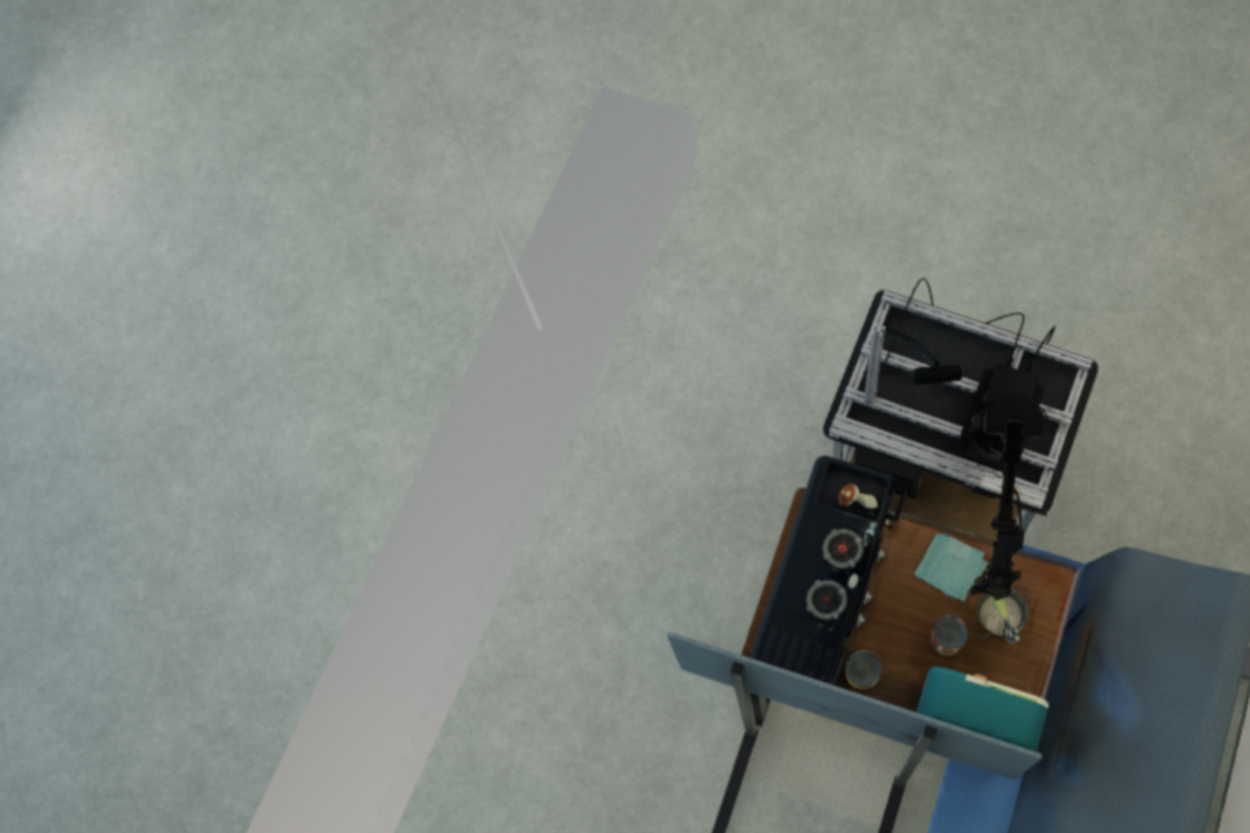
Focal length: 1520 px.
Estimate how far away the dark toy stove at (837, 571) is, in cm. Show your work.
True size ≈ 17.5 cm
Endpoints: (784, 554), (867, 582)
Apparent size = sqrt((867 - 784)^2 + (582 - 554)^2) = 88 px
Depth = focal length * true size / apparent size = 1520 * 17.5 / 88 = 302.3 cm
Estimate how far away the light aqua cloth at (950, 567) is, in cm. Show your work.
True size ≈ 10.8 cm
Endpoints: (938, 589), (965, 544)
Apparent size = sqrt((965 - 938)^2 + (589 - 544)^2) = 52 px
Depth = focal length * true size / apparent size = 1520 * 10.8 / 52 = 315.7 cm
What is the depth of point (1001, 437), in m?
2.991
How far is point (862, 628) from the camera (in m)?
3.037
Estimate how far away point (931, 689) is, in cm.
284.7
